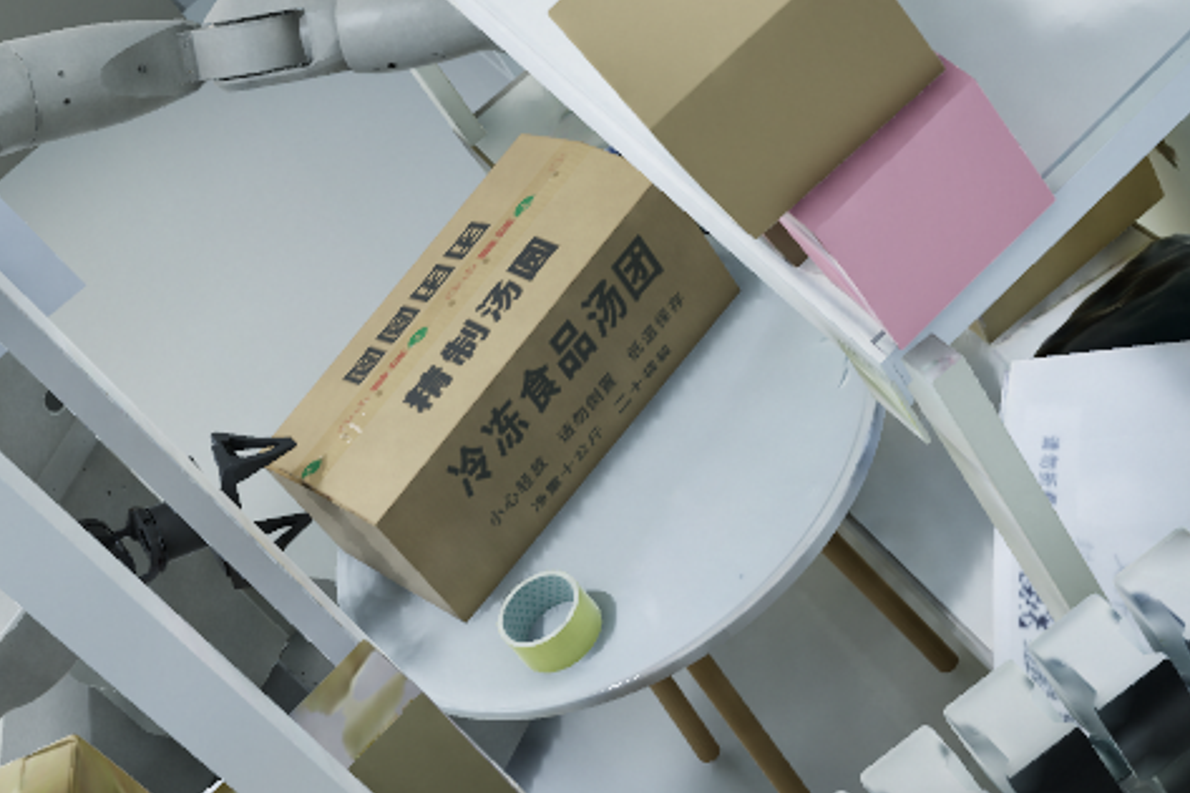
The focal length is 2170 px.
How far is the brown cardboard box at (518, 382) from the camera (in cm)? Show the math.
Real size ≈ 28.2 cm
Edge pixels: (397, 283), (606, 454)
Size in pixels = √((606 − 397)² + (454 − 283)²) = 270 px
Distance from the camera = focal length × real size ÷ size in pixels = 2170 × 28.2 ÷ 270 = 226.6 cm
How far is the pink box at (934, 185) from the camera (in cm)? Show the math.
Real size ≈ 14.3 cm
Edge pixels: (835, 285), (1000, 119)
Size in pixels = √((1000 − 835)² + (285 − 119)²) = 234 px
Distance from the camera = focal length × real size ÷ size in pixels = 2170 × 14.3 ÷ 234 = 132.6 cm
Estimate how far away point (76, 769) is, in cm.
176.5
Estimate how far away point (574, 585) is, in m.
2.026
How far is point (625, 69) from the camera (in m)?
1.283
